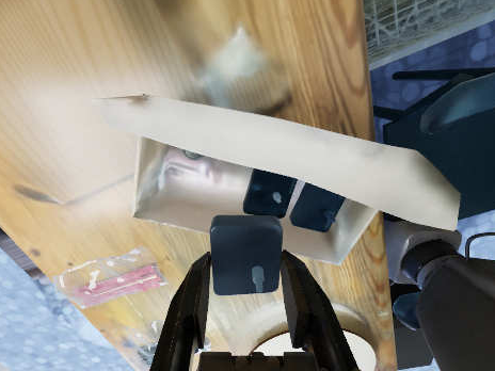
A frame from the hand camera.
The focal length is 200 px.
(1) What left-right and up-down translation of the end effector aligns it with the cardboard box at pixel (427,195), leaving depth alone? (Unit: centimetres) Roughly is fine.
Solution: right: 13 centimetres; up: 4 centimetres
